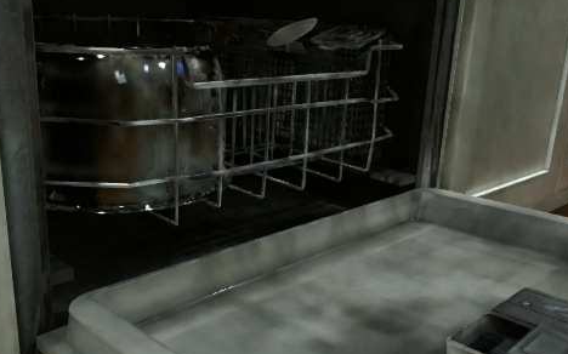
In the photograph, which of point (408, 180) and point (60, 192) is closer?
point (60, 192)

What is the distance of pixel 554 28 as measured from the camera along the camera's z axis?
101.1cm

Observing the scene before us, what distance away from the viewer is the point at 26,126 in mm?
432

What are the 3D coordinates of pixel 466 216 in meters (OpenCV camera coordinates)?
(0.238, 0.052, 0.780)

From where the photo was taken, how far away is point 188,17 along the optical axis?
3.858 ft

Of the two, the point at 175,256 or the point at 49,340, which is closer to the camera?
the point at 49,340

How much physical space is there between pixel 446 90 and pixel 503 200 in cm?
28.6

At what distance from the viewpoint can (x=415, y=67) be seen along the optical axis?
0.838 meters

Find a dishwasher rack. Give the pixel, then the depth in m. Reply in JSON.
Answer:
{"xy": [236, 169], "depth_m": 0.600}

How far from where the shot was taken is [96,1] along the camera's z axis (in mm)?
1048

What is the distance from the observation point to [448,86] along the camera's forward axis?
2.720 feet

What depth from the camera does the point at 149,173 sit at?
1.847 ft

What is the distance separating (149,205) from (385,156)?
43.5cm

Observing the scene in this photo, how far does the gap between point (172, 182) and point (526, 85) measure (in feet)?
2.192

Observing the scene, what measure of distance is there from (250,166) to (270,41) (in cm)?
28.5

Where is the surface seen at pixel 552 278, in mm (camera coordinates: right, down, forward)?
(285, 108, 633)

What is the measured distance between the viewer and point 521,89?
979 mm

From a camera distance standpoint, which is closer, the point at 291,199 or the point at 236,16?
the point at 291,199

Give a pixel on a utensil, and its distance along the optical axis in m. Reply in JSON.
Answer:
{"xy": [295, 32], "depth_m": 0.833}
